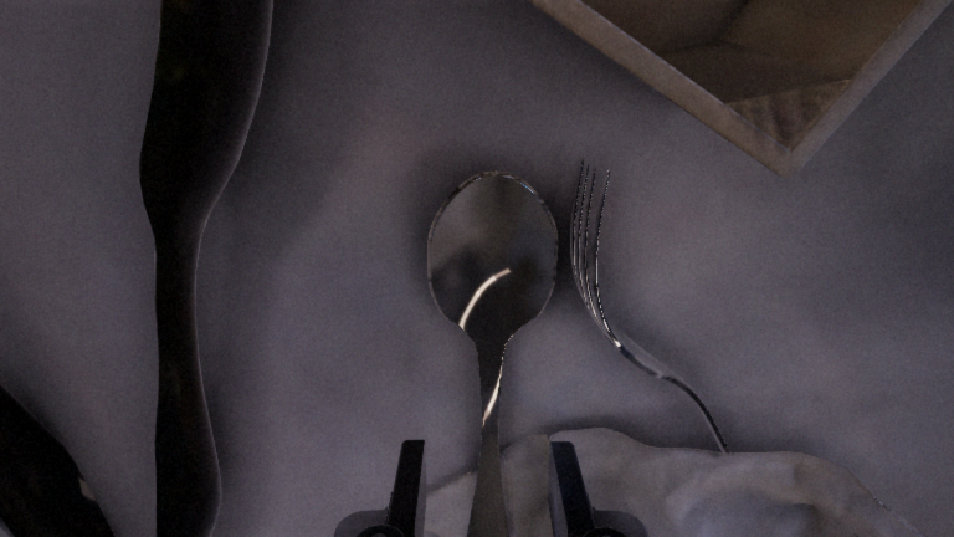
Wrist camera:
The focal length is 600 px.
Query: Could you estimate how far the silver fork seen at (627, 347) is from the camera?
Result: The camera is 182 millimeters from the silver fork seen at (627, 347).
Query: Must the end effector translate rightward to align with the silver fork seen at (627, 347)?
Result: yes
Query: Tell me the gap between the fingertips and the silver spoon seen at (485, 244).
Result: 67 millimeters in a straight line.
